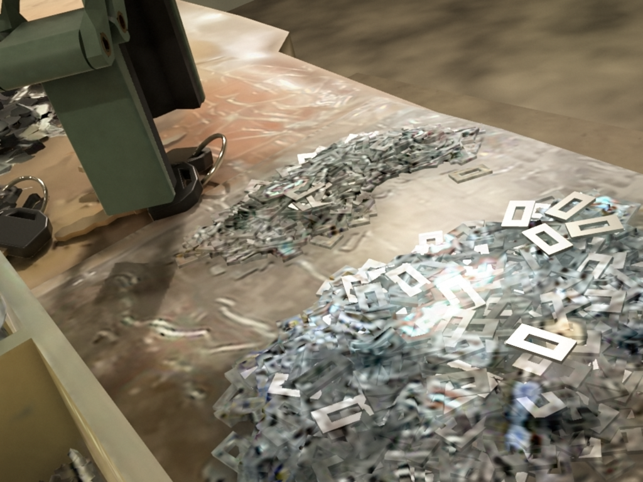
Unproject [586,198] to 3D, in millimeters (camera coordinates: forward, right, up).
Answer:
(195, 67, 11)

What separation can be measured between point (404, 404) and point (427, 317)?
0.028m

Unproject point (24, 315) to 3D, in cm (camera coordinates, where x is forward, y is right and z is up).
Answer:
(15.3, -5.9, -1.5)

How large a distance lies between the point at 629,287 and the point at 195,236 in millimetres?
129

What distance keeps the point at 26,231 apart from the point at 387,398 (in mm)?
169

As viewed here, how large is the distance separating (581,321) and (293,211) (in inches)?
3.87

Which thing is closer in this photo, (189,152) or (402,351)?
(402,351)

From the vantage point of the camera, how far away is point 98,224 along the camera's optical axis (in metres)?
0.273

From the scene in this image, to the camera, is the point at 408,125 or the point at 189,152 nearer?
the point at 408,125

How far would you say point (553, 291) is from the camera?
168 millimetres

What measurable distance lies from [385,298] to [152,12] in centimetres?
16.3

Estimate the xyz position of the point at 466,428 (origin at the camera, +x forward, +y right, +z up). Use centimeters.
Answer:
(14.3, 2.7, -3.5)

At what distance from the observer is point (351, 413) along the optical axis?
0.505ft

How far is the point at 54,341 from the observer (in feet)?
0.467

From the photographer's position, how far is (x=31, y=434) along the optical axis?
0.152m

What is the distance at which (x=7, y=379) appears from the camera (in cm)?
14.6

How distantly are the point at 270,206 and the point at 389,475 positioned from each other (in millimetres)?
113

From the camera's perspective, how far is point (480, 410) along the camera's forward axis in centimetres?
14.7

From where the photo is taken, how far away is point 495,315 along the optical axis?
167 mm

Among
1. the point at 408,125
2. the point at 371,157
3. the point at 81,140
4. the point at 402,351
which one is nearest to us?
the point at 402,351

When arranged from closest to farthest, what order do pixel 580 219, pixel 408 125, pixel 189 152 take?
1. pixel 580 219
2. pixel 408 125
3. pixel 189 152

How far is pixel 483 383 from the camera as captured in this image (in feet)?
0.493

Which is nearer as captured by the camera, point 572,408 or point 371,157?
point 572,408
